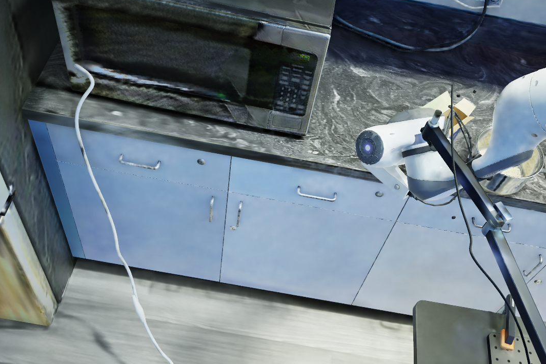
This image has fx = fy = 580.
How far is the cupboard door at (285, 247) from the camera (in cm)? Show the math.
Actual size ≈ 48.2 cm
Edge pixels: (224, 236), (373, 263)
Apparent size = √((373 - 224)² + (263 - 236)²) = 151 px
Depth = focal length × actual size / apparent size = 580 × 48.2 / 151 = 185.1 cm
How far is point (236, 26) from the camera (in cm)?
125.4
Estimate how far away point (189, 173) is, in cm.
159.3
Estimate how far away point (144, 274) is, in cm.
217.2
